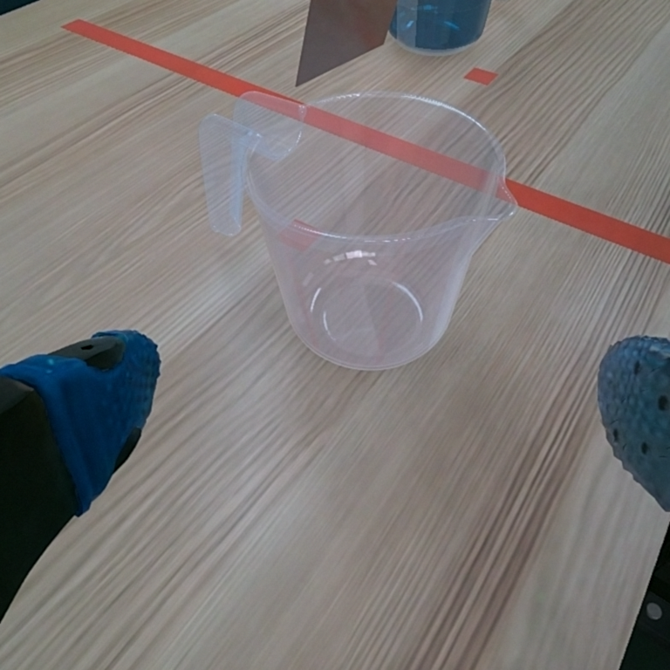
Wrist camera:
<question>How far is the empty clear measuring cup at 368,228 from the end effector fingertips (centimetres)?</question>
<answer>15.9cm</answer>
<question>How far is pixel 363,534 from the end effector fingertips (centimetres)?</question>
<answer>10.7cm</answer>
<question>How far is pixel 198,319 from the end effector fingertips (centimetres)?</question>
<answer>16.4cm</answer>
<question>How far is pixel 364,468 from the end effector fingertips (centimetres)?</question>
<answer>10.9cm</answer>
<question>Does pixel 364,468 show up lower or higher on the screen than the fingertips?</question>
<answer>lower</answer>
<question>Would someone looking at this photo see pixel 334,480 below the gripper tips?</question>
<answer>yes</answer>
